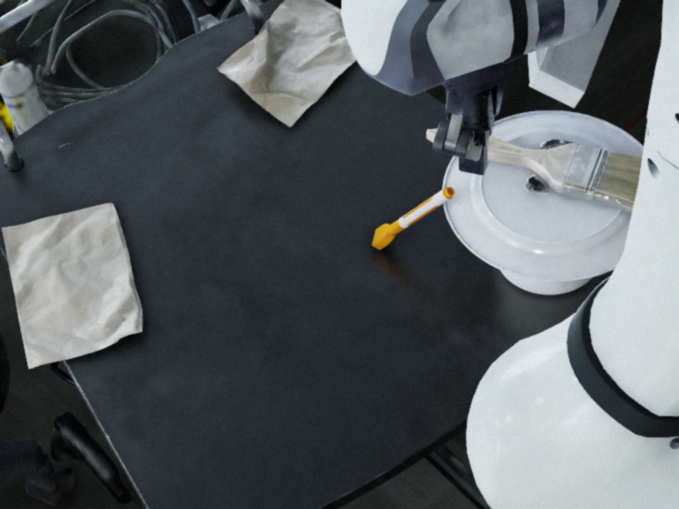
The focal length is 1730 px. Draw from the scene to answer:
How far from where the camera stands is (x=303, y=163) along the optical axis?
63.97 inches

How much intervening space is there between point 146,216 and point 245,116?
150 mm

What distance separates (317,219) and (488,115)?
0.278m

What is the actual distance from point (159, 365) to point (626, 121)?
1261mm

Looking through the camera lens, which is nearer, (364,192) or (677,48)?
(677,48)

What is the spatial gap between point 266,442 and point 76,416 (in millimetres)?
914

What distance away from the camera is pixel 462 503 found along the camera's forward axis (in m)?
2.188

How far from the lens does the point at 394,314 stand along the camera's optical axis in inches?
59.50

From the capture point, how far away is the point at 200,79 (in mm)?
1701

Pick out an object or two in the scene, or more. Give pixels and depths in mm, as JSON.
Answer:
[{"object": "beige napkin", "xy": [86, 272], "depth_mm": 1555}, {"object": "office chair", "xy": [29, 454], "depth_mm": 2135}, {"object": "paint brush", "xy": [598, 170], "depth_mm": 1461}, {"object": "orange white marker", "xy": [422, 208], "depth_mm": 1489}]

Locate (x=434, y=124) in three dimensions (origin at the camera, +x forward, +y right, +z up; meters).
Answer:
(1.647, 0.091, 0.124)

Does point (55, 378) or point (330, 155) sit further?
point (55, 378)

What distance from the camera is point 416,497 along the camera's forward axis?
86.52 inches

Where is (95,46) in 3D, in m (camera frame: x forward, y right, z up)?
(2.732, -0.386, 0.329)

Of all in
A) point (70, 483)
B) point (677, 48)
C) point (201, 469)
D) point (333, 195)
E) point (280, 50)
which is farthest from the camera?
point (70, 483)

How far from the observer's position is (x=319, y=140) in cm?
164.2

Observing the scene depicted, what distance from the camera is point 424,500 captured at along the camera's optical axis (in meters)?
2.194

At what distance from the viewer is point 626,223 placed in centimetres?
144.7
